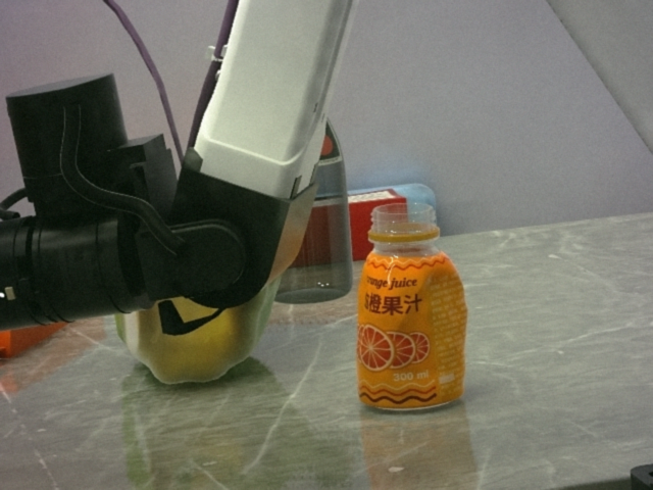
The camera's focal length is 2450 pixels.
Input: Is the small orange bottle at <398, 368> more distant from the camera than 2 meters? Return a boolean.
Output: False
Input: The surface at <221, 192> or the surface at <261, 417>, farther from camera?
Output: The surface at <261, 417>
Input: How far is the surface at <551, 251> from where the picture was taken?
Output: Approx. 1.86 meters
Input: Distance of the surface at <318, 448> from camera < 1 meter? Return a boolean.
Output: False
